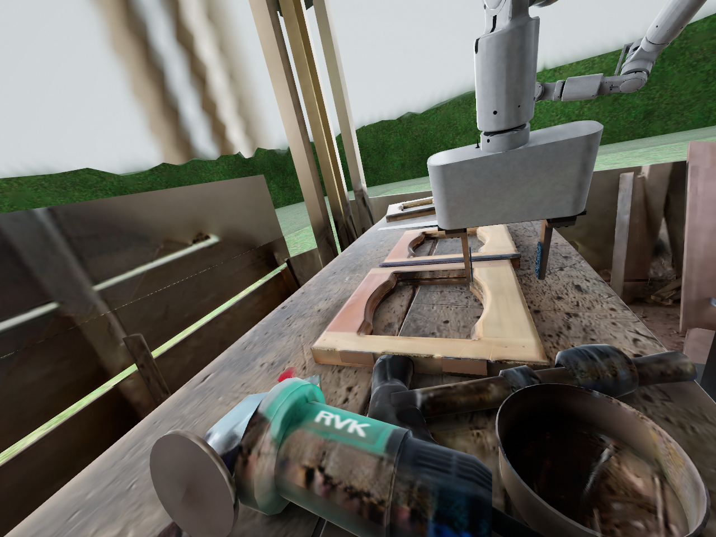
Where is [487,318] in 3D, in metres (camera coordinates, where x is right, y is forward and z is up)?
(0.177, 0.367, -0.068)

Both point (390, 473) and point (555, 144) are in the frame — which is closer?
point (390, 473)

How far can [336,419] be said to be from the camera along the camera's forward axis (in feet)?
0.715

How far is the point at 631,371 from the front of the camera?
0.800 feet

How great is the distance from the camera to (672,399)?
24.6cm

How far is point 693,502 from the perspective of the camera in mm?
162

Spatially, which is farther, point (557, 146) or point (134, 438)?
point (134, 438)

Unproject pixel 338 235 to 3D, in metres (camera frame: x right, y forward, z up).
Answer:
(-0.166, 2.237, 0.278)

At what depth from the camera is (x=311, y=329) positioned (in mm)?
491

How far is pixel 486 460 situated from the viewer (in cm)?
23.3

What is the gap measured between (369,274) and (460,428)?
0.376m

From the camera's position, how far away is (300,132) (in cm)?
182.4

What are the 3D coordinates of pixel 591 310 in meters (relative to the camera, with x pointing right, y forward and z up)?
(0.331, 0.380, -0.060)

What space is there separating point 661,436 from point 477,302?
0.279m

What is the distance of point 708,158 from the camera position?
128.5cm

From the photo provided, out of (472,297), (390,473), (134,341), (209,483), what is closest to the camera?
(390,473)

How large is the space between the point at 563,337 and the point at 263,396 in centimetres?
36.9

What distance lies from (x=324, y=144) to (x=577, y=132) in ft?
6.354

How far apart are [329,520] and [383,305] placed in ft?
1.147

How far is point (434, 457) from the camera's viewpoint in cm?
18.4

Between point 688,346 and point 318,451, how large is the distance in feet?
5.173

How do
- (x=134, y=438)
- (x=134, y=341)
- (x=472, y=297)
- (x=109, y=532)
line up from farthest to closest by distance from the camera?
(x=134, y=341) → (x=472, y=297) → (x=134, y=438) → (x=109, y=532)

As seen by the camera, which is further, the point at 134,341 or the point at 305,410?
the point at 134,341
